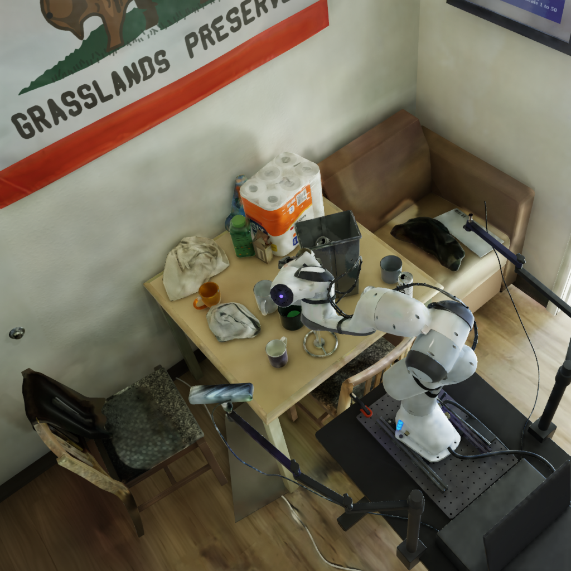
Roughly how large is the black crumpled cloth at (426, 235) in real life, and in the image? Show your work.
Physical size ≈ 34.9 cm
Edges: (404, 222), (464, 257)
Apparent size = √((464 - 404)² + (257 - 222)²) = 69 px
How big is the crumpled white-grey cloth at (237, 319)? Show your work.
Physical size ≈ 19.0 cm
Edges: (208, 325), (255, 317)
Apparent size = √((255 - 208)² + (325 - 317)²) = 48 px
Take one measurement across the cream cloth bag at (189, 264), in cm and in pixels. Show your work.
Physical size ≈ 29.0 cm
Edges: (164, 285), (216, 243)
Apparent size = √((216 - 164)² + (285 - 243)²) = 67 px
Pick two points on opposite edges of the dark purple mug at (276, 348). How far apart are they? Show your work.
Physical size ≈ 10.7 cm
Edges: (276, 339), (277, 367)
Apparent size = √((277 - 276)² + (367 - 339)²) = 28 px
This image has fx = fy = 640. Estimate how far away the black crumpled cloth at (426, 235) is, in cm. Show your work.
Distance = focal length × physical size / apparent size = 640 × 34.9 / 69 = 323.7 cm
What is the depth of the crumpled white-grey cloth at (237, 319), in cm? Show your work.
Distance = focal length × physical size / apparent size = 640 × 19.0 / 48 = 253.3 cm
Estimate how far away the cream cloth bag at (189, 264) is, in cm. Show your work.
Distance = focal length × physical size / apparent size = 640 × 29.0 / 67 = 277.0 cm
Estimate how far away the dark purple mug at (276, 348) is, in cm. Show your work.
Distance = focal length × physical size / apparent size = 640 × 10.7 / 28 = 244.6 cm
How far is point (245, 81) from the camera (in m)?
2.509
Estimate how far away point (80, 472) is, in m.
2.287
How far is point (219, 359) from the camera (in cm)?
248.4
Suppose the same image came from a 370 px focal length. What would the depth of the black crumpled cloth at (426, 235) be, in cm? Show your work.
Distance = focal length × physical size / apparent size = 370 × 34.9 / 69 = 187.1 cm
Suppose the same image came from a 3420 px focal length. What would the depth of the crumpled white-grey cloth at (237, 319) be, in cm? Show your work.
Distance = focal length × physical size / apparent size = 3420 × 19.0 / 48 = 1353.8 cm
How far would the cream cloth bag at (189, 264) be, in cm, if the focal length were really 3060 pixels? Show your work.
Distance = focal length × physical size / apparent size = 3060 × 29.0 / 67 = 1324.5 cm
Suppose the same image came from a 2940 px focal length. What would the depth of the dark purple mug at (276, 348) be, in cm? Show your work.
Distance = focal length × physical size / apparent size = 2940 × 10.7 / 28 = 1123.5 cm
